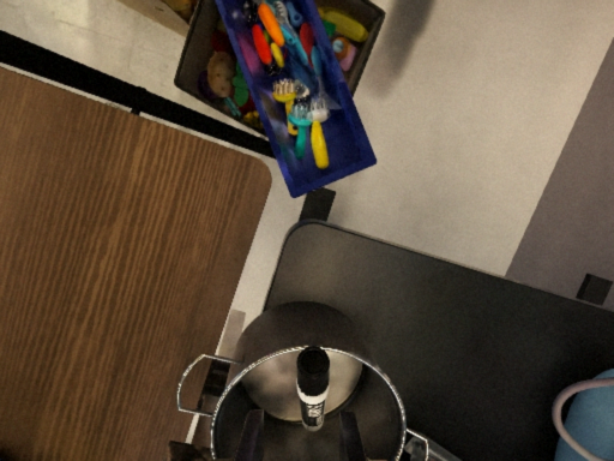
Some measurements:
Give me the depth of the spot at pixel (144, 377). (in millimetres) 280 mm
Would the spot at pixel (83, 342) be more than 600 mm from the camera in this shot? no
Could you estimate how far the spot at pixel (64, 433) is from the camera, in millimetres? 284 mm
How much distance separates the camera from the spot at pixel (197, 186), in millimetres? 256 mm
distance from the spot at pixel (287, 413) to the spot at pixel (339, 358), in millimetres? 52 mm
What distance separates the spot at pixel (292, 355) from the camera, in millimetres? 248 mm
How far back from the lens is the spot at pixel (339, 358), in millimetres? 251 mm
